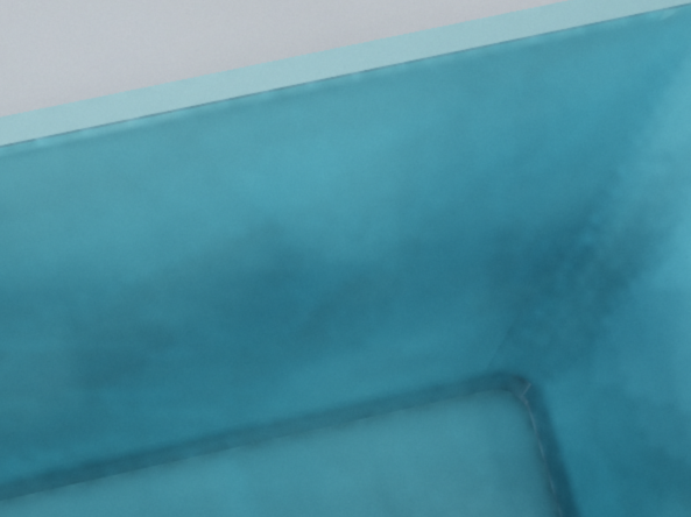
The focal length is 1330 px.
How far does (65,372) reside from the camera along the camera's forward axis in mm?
104

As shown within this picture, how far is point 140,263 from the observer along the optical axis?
0.293 feet

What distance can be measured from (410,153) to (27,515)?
0.063 meters

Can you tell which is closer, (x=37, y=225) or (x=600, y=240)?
(x=37, y=225)

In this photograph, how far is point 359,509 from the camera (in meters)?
0.129

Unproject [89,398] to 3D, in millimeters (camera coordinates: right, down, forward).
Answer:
(-22, 12, 111)

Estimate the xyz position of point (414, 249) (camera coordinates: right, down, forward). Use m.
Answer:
(0.005, -0.001, 0.099)

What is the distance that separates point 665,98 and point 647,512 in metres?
0.041

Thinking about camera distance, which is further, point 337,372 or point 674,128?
point 337,372

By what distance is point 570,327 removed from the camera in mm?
119

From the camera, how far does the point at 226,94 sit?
0.074m

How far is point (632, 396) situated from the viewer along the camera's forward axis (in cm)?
11.0

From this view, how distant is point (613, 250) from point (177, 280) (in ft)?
0.115

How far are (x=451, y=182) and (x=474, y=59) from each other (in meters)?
0.015

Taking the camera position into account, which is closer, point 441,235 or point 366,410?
point 441,235

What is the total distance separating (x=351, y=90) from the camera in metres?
0.076

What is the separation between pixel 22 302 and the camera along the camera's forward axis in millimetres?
90

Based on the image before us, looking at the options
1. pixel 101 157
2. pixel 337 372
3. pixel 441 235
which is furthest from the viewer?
pixel 337 372

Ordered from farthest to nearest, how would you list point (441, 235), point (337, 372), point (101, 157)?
point (337, 372), point (441, 235), point (101, 157)

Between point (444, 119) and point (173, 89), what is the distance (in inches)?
0.69

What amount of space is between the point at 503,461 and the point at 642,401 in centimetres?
2.6

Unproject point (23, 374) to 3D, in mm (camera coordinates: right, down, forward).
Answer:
(-25, 9, 102)

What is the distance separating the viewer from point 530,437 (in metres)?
0.133
